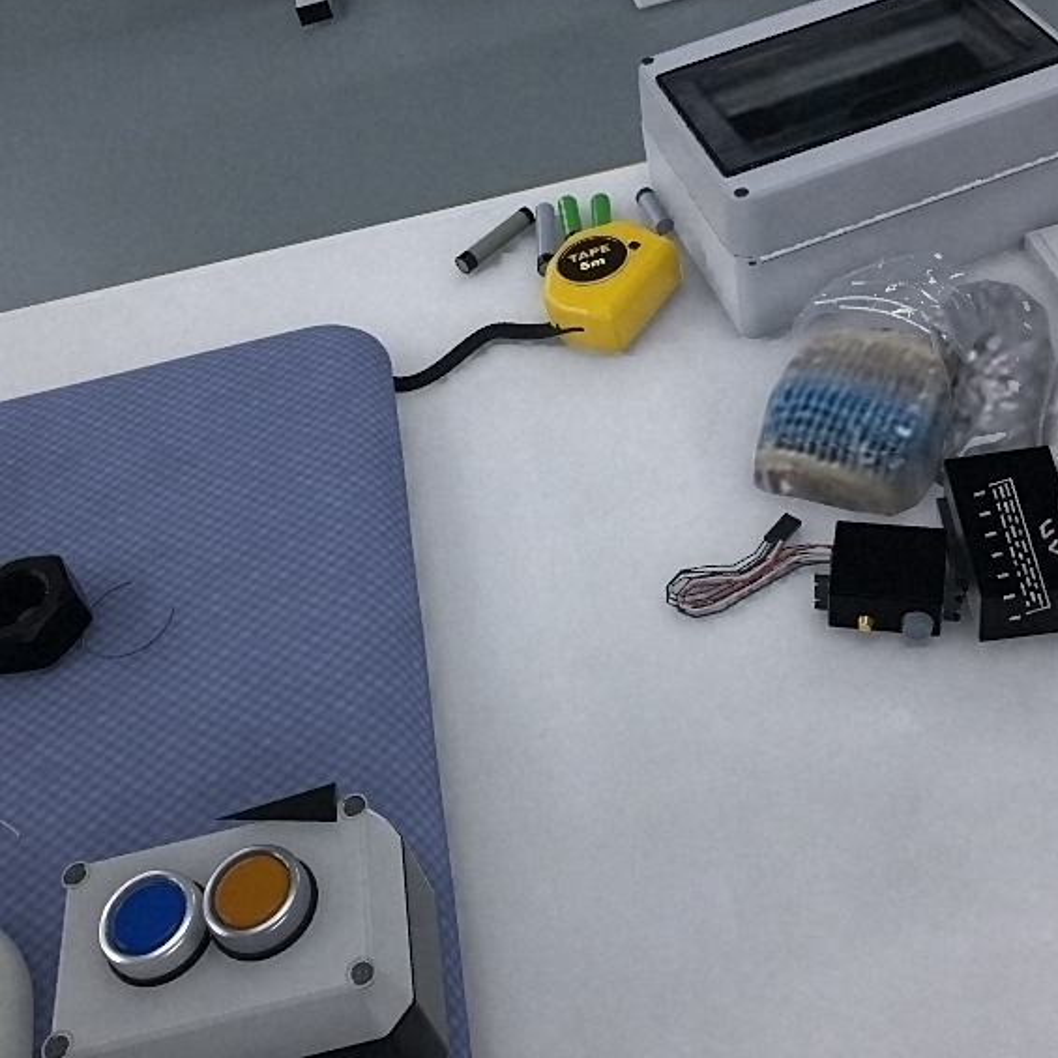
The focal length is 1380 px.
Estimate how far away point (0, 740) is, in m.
0.54
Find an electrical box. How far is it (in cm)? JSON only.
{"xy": [888, 133], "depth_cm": 61.9}
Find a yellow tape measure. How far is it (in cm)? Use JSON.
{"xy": [639, 276], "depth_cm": 66.4}
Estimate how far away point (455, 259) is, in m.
0.73
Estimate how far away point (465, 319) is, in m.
0.71
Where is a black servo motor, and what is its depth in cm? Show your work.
Position in the image: (890, 577)
Edges: (885, 630), (893, 524)
Apparent size = √((893 − 885)² + (630 − 524)²) = 106 px
Real size ≈ 4.1 cm
Distance from the camera = focal length × real size / apparent size = 1380 × 4.1 / 106 = 53.4 cm
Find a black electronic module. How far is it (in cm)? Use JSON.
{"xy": [991, 521], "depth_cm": 52.4}
